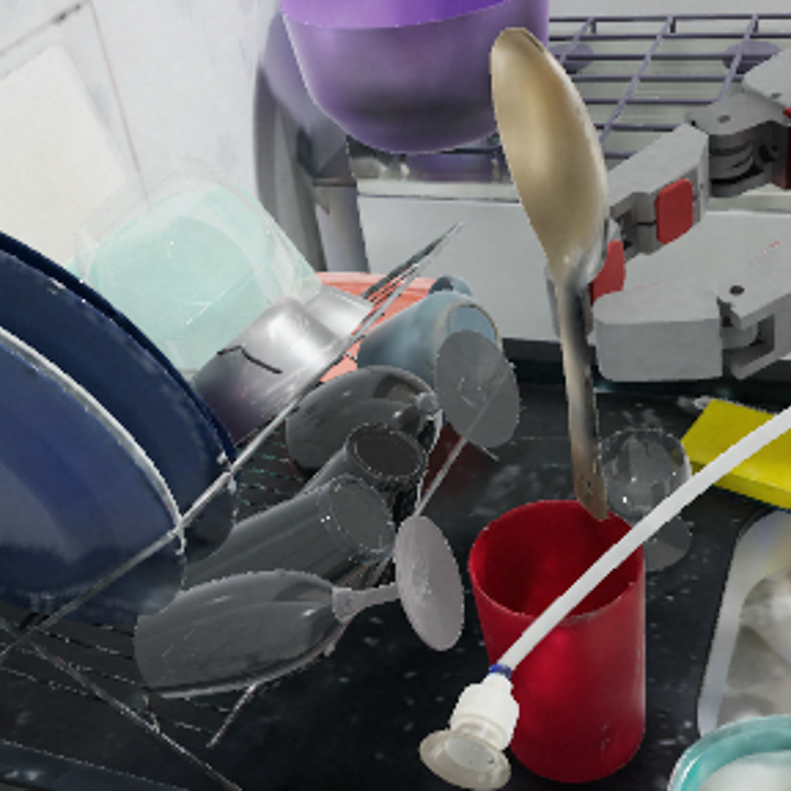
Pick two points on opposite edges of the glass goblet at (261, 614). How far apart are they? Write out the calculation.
Physical span ≈ 17.1 cm
Edge pixels: (134, 639), (460, 577)
Apparent span = √((460 − 134)² + (639 − 577)²) = 332 px
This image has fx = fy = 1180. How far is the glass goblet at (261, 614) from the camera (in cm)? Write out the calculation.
Distance from the camera = focal length × physical span / apparent span = 1180 × 17.1 / 332 = 60.8 cm
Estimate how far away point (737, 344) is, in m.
0.491
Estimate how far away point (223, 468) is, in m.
0.566
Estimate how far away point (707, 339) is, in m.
0.482
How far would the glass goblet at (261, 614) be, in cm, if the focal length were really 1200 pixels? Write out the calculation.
Distance from the camera = focal length × physical span / apparent span = 1200 × 17.1 / 332 = 61.8 cm
